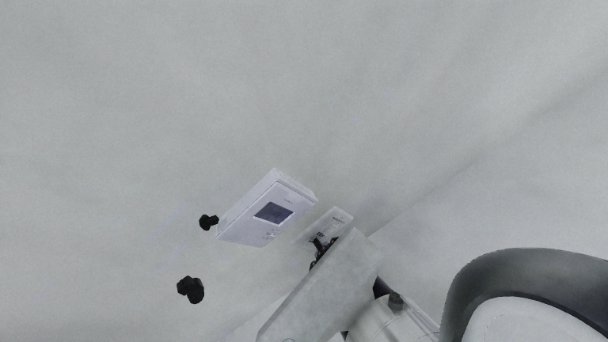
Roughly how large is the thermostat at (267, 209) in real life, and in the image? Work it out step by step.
True size ≈ 11.9 cm
Edge pixels: (233, 242), (298, 182)
Apparent size = sqrt((298 - 233)^2 + (242 - 182)^2) = 88 px
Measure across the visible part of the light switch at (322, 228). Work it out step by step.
True size ≈ 11.4 cm
Edge pixels: (299, 246), (345, 212)
Apparent size = sqrt((345 - 299)^2 + (246 - 212)^2) = 57 px
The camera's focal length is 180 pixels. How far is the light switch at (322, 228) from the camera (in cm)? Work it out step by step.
Distance = focal length * true size / apparent size = 180 * 11.4 / 57 = 36.0 cm
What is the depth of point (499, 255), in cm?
9.7
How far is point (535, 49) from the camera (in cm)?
23.6
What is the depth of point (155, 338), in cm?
40.8
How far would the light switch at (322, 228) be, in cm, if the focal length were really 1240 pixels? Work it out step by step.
Distance = focal length * true size / apparent size = 1240 * 11.4 / 57 = 248.0 cm
